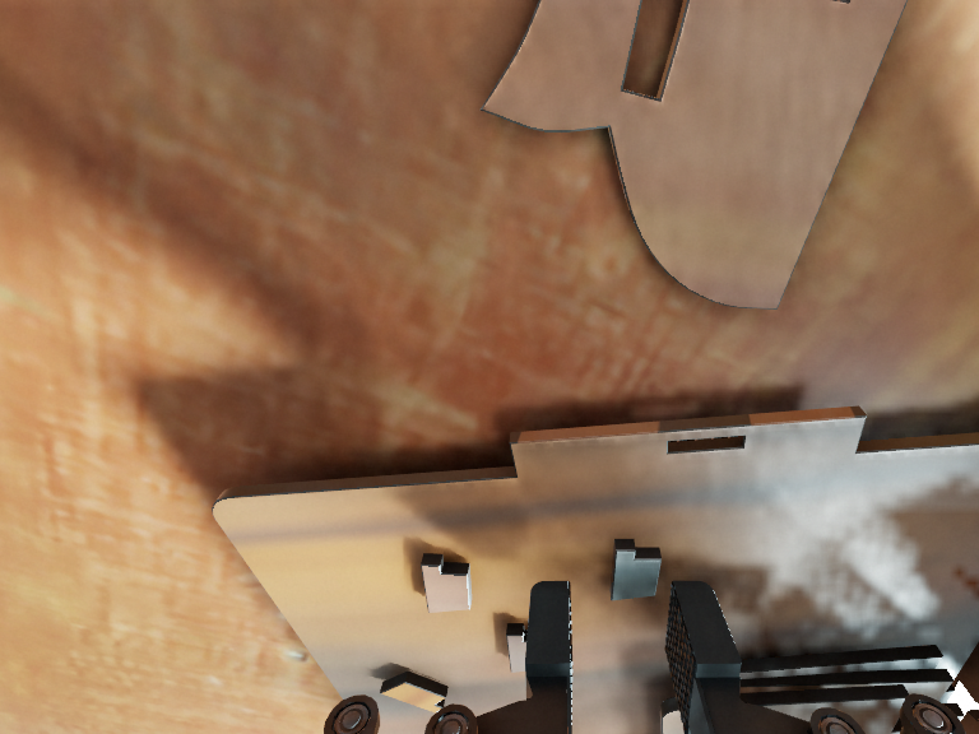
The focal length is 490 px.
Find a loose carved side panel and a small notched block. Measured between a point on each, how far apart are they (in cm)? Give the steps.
Loose carved side panel: at (790, 91), depth ≈ 6.8 cm
Small notched block: at (414, 686), depth ≈ 12.9 cm
Difference in the image plane ≈ 14.0 cm
Depth difference = 12.9 - 6.8 = 6.1 cm
Distance = √(difference in the image plane² + depth difference²) = √(14.0² + 6.1²) = 15.3 cm
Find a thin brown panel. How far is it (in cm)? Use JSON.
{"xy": [917, 684], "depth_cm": 12.0}
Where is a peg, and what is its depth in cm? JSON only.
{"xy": [455, 591], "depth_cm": 10.6}
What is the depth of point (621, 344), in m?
0.09
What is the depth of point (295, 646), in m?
0.15
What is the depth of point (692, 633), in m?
0.09
